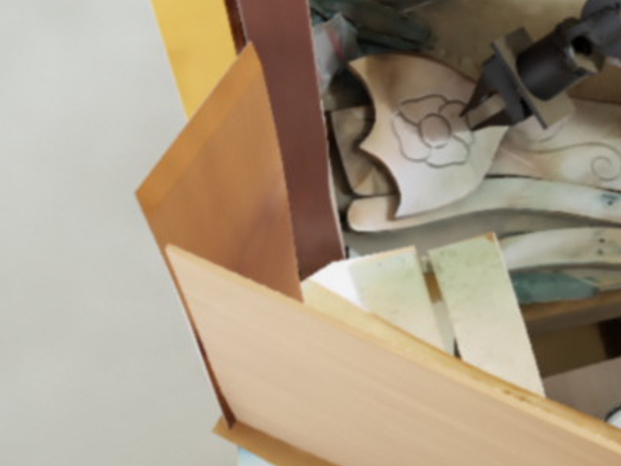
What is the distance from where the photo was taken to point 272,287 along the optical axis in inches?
45.66

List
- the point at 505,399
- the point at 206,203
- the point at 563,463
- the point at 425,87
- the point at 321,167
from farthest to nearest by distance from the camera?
the point at 425,87, the point at 321,167, the point at 206,203, the point at 563,463, the point at 505,399

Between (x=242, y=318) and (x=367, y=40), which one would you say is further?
(x=367, y=40)

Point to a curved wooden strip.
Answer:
(569,246)

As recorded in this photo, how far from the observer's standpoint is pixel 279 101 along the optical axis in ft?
3.457

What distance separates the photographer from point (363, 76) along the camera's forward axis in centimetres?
154.9

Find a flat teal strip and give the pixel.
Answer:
(525,293)

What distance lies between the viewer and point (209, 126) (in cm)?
91.3

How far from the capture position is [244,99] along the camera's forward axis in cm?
93.6

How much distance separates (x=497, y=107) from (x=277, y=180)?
1.794 ft

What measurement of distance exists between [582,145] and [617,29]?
288 mm

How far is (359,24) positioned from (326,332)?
2.745 feet

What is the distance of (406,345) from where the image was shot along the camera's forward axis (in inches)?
49.50

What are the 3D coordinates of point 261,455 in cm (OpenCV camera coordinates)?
(-4.2, 19.3, 121.5)

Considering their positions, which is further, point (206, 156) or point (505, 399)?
point (206, 156)

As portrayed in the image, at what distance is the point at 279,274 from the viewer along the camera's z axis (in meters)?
1.160

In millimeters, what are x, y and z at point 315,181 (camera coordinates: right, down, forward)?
(4, -44, 1201)

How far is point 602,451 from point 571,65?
576 millimetres

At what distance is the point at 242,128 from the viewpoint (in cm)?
95.4
